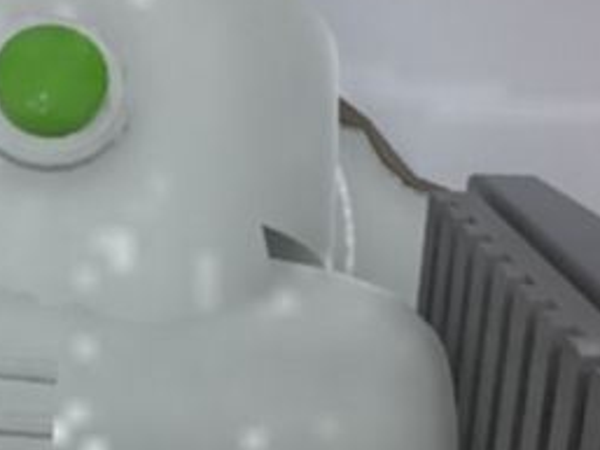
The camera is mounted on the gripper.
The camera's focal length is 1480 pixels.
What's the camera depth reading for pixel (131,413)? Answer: 7.9 centimetres
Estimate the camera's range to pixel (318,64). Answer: 9.9 centimetres
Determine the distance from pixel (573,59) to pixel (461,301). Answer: 6.8 centimetres
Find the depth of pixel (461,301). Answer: 9.1 centimetres
